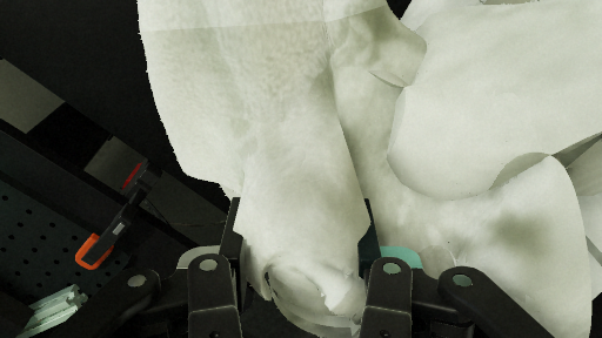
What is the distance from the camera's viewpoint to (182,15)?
172mm

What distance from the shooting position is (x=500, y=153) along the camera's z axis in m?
0.15

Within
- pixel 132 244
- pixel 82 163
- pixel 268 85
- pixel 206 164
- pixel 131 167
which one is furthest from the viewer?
pixel 131 167

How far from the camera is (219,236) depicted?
150.2 centimetres

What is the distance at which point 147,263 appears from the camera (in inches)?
22.77

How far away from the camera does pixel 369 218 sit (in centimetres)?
16.4

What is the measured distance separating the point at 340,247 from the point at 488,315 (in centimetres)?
4.5

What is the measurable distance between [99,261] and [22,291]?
11.5cm

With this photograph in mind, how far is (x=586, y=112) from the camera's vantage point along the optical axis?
0.440 ft

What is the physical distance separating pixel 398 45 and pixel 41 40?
0.45m

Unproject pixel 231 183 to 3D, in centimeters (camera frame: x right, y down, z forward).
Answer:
(-2.8, 0.6, 20.1)

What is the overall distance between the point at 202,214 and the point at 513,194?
136.5 centimetres

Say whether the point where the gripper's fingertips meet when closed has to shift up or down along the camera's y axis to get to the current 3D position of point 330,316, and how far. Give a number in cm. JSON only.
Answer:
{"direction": "down", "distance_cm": 3.1}

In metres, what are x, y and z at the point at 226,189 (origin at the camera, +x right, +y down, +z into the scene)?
(-0.033, 0.009, 0.222)

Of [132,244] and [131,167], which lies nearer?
[132,244]

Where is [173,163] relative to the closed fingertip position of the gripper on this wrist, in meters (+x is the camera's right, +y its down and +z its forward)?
(-0.146, -0.024, 0.387)

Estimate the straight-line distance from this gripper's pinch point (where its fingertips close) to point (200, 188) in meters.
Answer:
0.42

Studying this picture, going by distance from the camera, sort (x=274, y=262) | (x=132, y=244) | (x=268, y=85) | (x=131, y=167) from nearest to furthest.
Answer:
1. (x=274, y=262)
2. (x=268, y=85)
3. (x=132, y=244)
4. (x=131, y=167)

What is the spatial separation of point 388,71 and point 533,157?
0.06 metres

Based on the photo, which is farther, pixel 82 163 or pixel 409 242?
pixel 82 163

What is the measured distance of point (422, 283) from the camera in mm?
140

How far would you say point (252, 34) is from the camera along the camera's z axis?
0.17 meters

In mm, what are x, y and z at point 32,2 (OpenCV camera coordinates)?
(-264, -163, 489)

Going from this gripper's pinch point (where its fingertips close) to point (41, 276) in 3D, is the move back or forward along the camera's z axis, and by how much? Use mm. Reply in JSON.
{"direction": "forward", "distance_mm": 381}

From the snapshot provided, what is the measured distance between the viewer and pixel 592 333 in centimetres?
70.9

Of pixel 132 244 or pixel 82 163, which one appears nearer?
pixel 132 244
